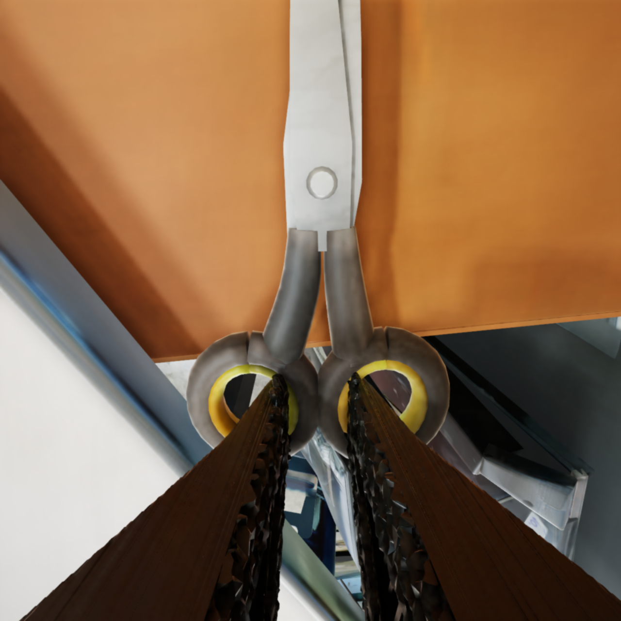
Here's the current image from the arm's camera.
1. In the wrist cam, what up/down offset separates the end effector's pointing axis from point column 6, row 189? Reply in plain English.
According to the wrist camera, point column 6, row 189 sits relative to the claw's center line at 5.2 cm up.
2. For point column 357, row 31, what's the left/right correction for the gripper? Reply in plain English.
The sideways correction needed to align the end effector with point column 357, row 31 is 0.6 cm to the right.
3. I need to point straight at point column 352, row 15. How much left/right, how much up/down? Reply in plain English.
The alignment correction needed for point column 352, row 15 in the end effector's frame is 0.5 cm to the right and 8.4 cm up.
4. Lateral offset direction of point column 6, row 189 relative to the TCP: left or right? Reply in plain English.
From the hand's current position, point column 6, row 189 is to the left.
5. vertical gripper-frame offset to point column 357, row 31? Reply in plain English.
The TCP, moving up or down in the tool frame to center on point column 357, row 31, needs to go 8.1 cm up.
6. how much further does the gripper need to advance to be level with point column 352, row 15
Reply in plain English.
Projected onto the approach axis, the distance from the fingertips to point column 352, row 15 comes to 0.7 cm.
